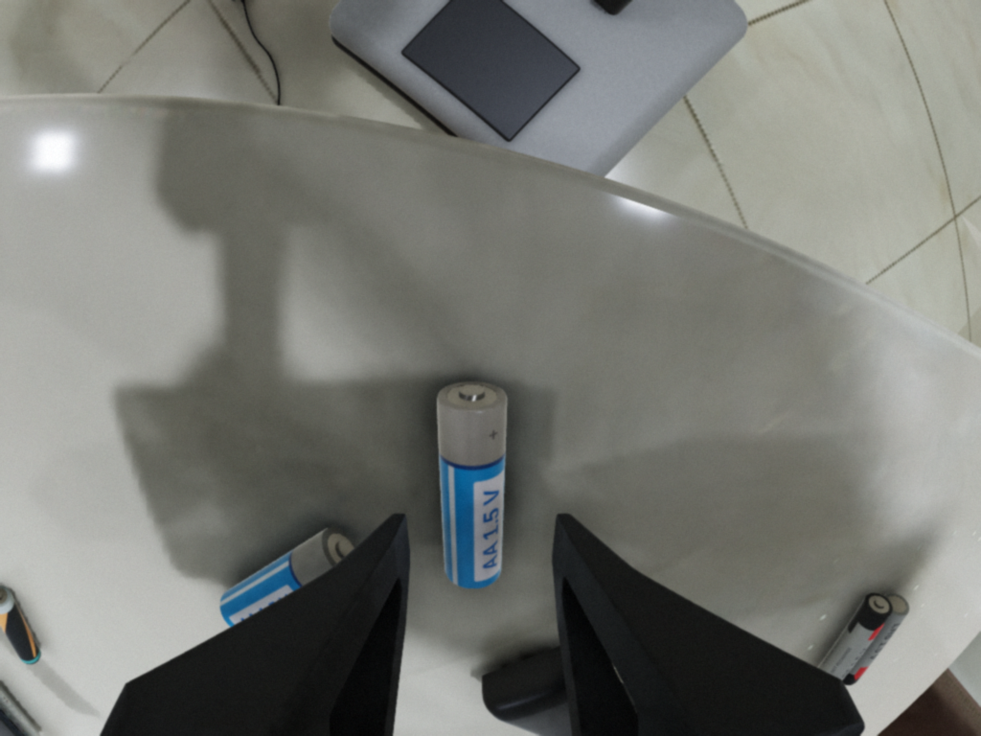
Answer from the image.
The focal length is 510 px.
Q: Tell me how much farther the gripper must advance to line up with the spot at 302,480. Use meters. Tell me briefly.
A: 0.010 metres.
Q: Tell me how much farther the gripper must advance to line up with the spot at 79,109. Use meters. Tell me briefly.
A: 0.010 metres.
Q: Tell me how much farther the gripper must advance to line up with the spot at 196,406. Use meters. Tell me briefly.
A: 0.010 metres.
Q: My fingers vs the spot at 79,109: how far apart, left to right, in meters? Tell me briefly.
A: Maybe 0.092 metres left.
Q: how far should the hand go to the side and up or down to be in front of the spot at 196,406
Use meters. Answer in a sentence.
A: Shift 0.069 metres left and 0.028 metres up.
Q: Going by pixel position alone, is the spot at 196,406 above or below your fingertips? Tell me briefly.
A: In the shot, the spot at 196,406 is above the fingertips.
